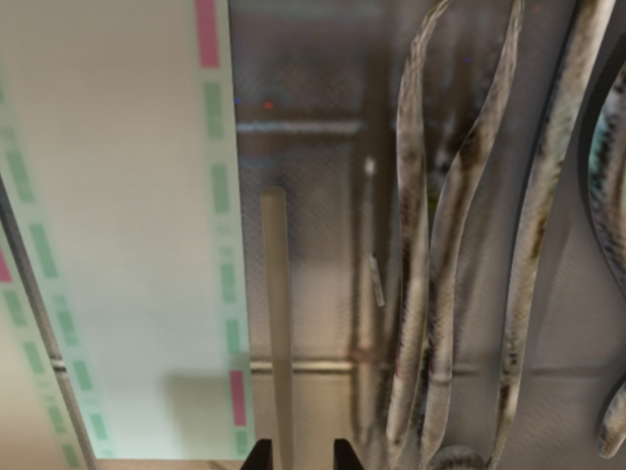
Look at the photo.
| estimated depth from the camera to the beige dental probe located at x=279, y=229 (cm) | 11.2 |
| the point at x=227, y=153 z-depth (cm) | 10.6 |
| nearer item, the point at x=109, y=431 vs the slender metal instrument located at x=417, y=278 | slender metal instrument located at x=417, y=278 |
